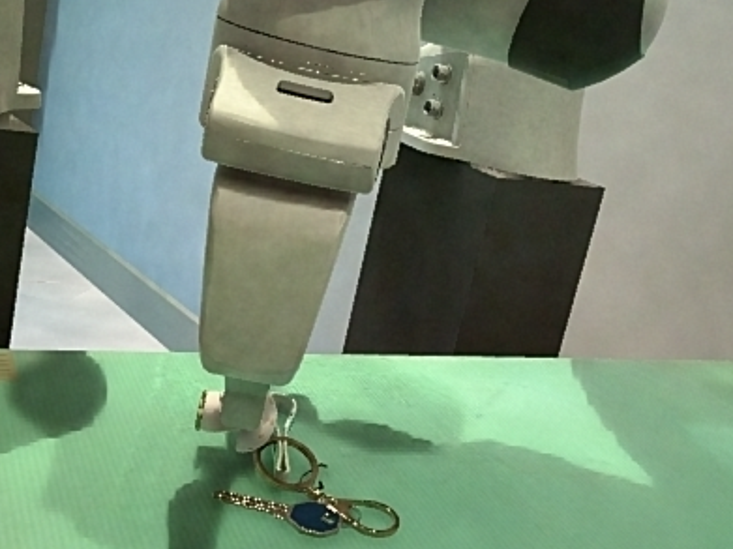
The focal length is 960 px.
What depth does the camera see the spot at pixel (169, 107) at (feet)? 7 ft
Depth-wise, which is further back, the keychain at pixel (308, 510) or the spot at pixel (38, 373)? the spot at pixel (38, 373)
Give me the depth of the spot at pixel (145, 89). (in feet) 8 ft
Which one is more distant from the lens: the spot at pixel (145, 126) or the spot at pixel (602, 310)? the spot at pixel (145, 126)
What's the camera's distance to the spot at pixel (705, 188) (feet)? 4 ft
